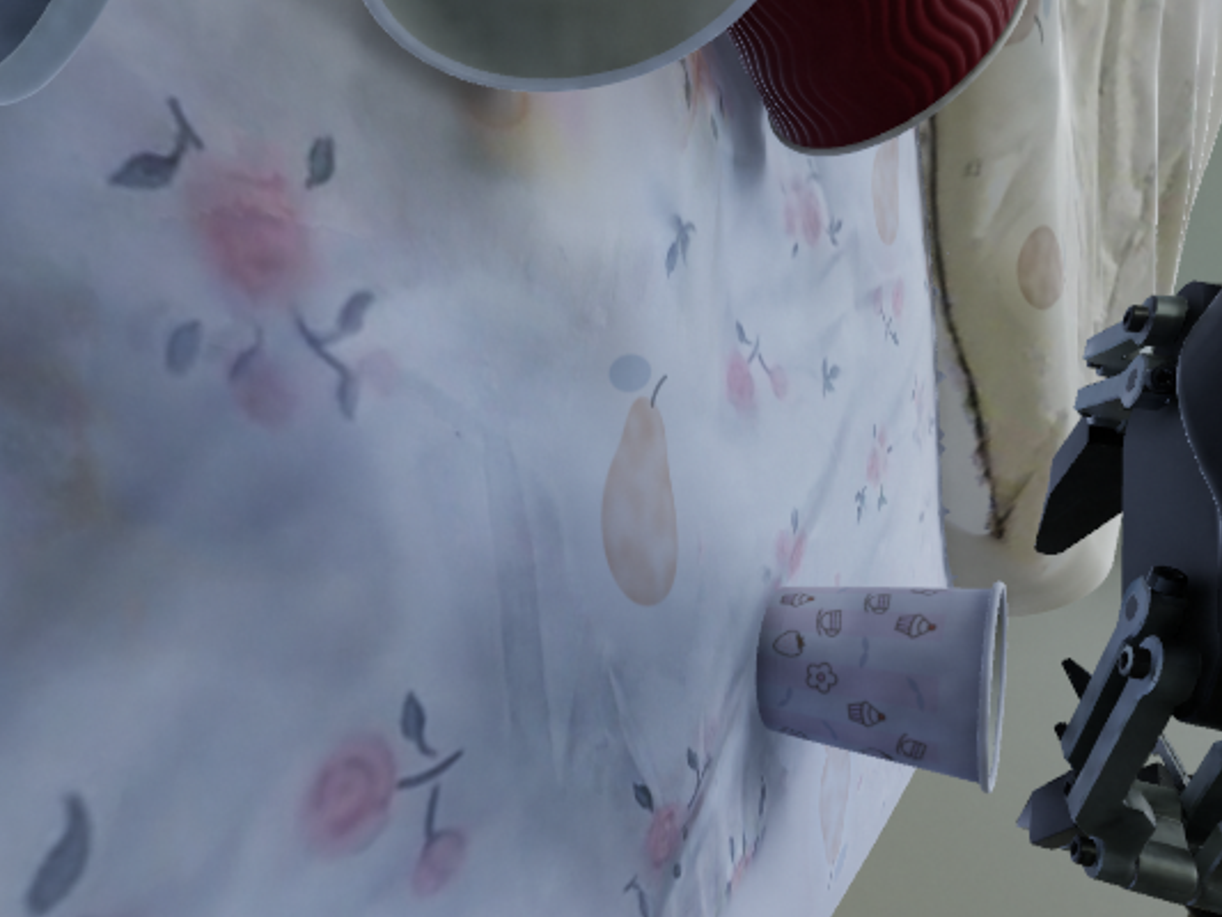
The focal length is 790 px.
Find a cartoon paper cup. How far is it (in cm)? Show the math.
Pixel: (945, 672)
Edge pixels: (881, 587), (881, 758)
Size in pixels = 758 - 587 = 171 px
Actual size ≈ 5.6 cm
Depth = focal length × actual size / size in pixels = 790 × 5.6 / 171 = 25.9 cm
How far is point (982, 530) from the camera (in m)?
0.55
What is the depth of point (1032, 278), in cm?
47.6
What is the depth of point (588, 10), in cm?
15.8
